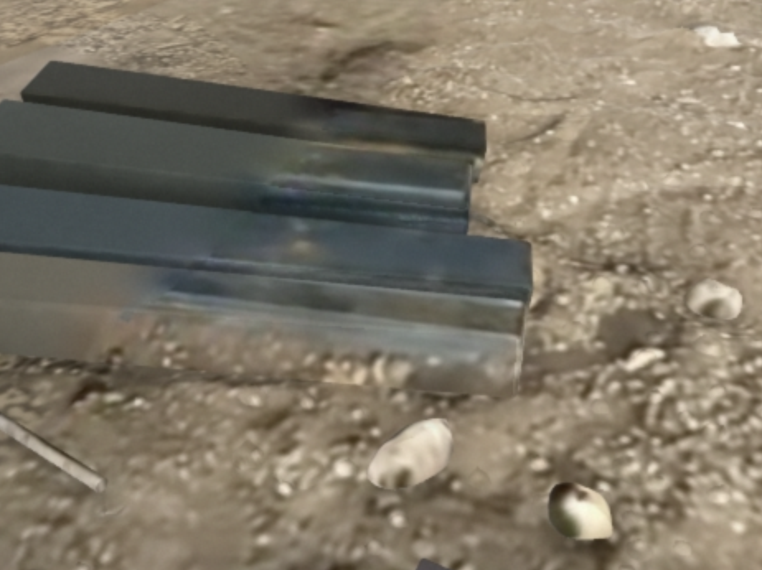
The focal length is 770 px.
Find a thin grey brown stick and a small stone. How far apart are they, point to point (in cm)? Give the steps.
Thin grey brown stick: pixel (0, 420), depth ~ 21.8 cm
Small stone: pixel (574, 513), depth ~ 18.4 cm
Difference in the image plane ~ 15.4 cm
Depth difference = 21.8 - 18.4 = 3.4 cm
Distance = sqrt(difference in the image plane**2 + depth difference**2) = sqrt(15.4**2 + 3.4**2) = 15.8 cm
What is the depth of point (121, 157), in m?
0.31
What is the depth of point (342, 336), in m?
0.23
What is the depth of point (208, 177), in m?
0.29
